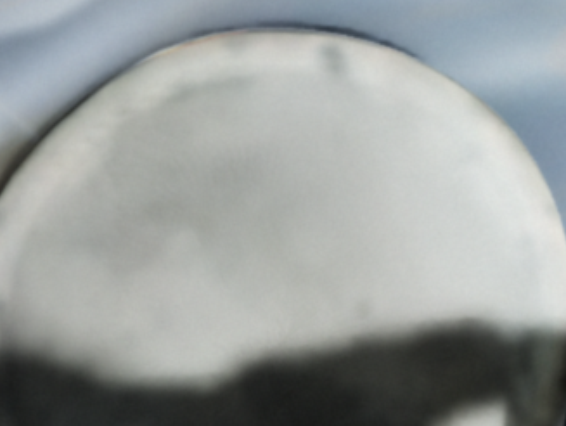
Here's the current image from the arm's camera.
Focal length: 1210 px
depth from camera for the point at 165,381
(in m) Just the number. 0.171
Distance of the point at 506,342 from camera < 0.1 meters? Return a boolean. false
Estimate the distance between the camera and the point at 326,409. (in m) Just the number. 0.172
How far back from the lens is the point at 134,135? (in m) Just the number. 0.168
